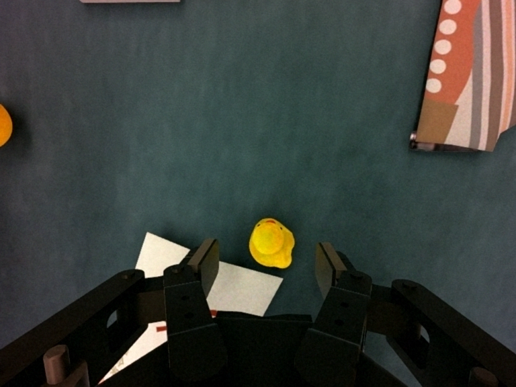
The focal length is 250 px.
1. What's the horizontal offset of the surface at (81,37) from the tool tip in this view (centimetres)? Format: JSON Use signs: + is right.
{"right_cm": -14.2}
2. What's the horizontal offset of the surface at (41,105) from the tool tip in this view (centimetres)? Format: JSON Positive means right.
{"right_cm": -18.2}
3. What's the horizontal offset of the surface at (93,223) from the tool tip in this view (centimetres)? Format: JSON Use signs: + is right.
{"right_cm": -15.1}
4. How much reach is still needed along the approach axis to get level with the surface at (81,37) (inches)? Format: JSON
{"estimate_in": 2.4}
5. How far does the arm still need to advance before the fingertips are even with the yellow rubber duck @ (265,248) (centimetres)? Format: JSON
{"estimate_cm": 2.6}
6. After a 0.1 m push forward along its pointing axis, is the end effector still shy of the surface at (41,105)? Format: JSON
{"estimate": false}
